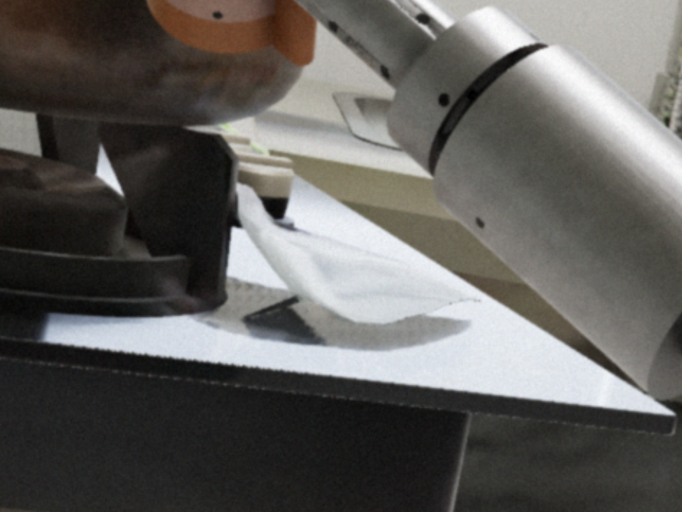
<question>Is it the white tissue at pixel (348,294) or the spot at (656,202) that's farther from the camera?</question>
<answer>white tissue at pixel (348,294)</answer>
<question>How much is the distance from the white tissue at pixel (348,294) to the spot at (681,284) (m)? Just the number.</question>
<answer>0.40</answer>
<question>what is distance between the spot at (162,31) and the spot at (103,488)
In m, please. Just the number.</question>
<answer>0.18</answer>
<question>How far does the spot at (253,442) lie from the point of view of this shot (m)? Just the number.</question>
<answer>1.27</answer>
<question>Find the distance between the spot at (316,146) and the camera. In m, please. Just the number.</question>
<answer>2.71</answer>
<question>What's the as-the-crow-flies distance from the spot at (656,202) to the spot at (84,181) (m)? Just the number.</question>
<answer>0.47</answer>
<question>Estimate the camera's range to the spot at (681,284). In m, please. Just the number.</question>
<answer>0.90</answer>
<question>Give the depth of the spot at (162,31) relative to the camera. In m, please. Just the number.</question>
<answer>1.22</answer>
